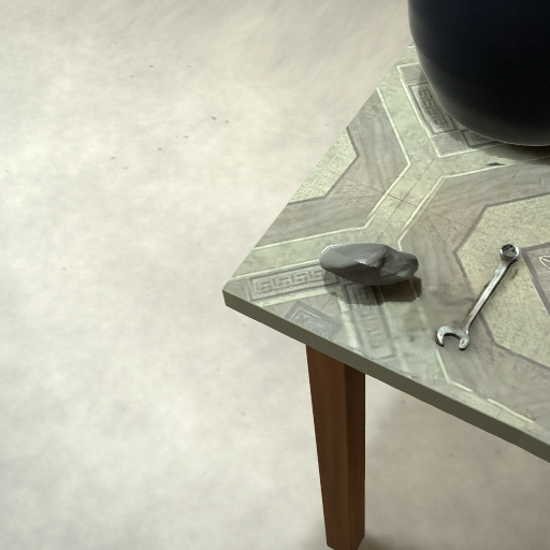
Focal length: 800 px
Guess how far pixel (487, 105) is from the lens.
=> About 30.0 inches
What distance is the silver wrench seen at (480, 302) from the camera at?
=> About 27.8 inches
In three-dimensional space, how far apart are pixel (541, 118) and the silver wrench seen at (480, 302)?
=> About 7.5 inches
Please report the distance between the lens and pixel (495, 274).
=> About 28.4 inches
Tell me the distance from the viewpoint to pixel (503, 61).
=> About 27.9 inches
